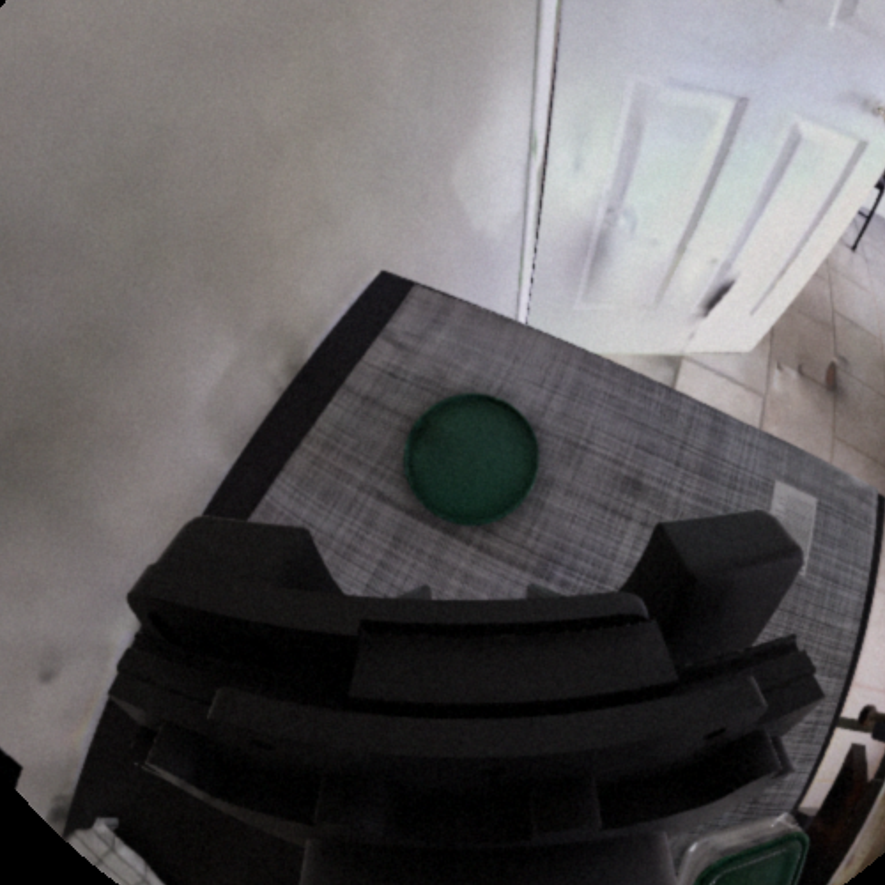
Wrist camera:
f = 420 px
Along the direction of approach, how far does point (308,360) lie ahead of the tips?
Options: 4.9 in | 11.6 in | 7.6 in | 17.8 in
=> 7.6 in
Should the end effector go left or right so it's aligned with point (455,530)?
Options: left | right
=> left
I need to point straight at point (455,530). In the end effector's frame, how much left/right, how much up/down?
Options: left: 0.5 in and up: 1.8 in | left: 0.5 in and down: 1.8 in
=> left: 0.5 in and down: 1.8 in
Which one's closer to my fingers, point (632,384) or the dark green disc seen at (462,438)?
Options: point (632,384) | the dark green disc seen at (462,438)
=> the dark green disc seen at (462,438)
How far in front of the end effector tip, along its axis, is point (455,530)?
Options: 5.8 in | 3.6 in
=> 3.6 in
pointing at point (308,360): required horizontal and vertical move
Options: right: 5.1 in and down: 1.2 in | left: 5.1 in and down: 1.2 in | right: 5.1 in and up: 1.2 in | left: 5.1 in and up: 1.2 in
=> left: 5.1 in and up: 1.2 in
